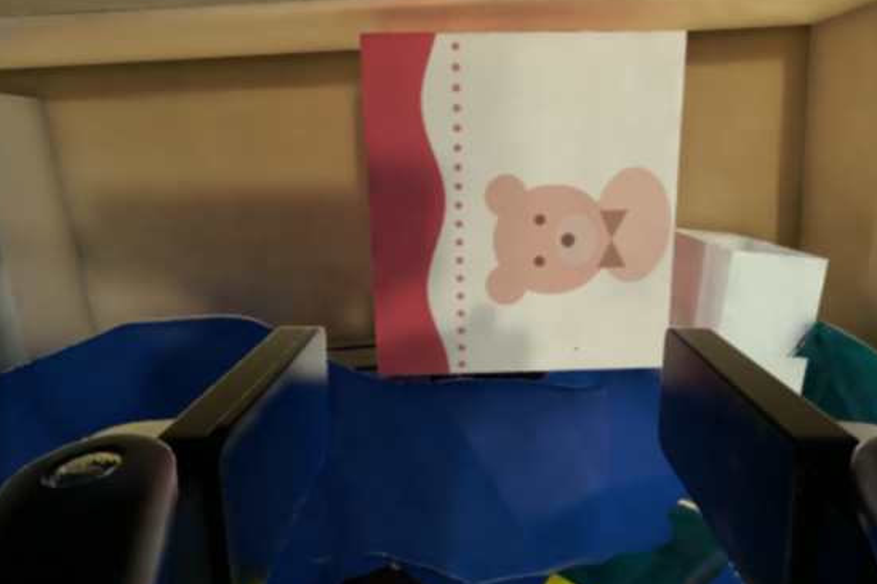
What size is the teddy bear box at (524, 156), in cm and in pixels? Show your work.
True span ≈ 12.8 cm
Opposite edges: (523, 32), (526, 371)
Span in the image = √((526 - 523)² + (371 - 32)²) = 339 px
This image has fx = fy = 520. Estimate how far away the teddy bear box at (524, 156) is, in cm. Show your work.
Distance = focal length · true span / span in the image = 520 · 12.8 / 339 = 19.6 cm
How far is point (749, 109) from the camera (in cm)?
25.9
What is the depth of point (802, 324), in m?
0.200
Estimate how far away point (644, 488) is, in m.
0.216
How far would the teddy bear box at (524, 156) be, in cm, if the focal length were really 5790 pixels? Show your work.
Distance = focal length · true span / span in the image = 5790 · 12.8 / 339 = 218.6 cm
